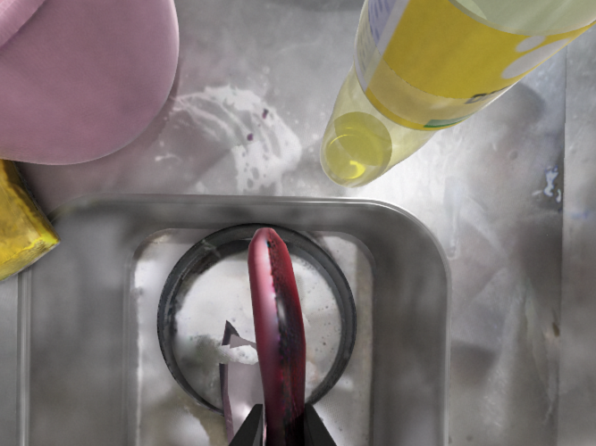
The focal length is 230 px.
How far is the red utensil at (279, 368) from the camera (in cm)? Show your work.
True span ≈ 1.6 cm
Endpoints: (260, 369), (305, 367)
Span in the image = √((305 - 260)² + (369 - 367)²) = 45 px
Distance = focal length × true span / span in the image = 230 × 1.6 / 45 = 8.2 cm
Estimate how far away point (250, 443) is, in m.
0.065
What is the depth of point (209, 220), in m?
0.330
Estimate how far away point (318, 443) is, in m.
0.065
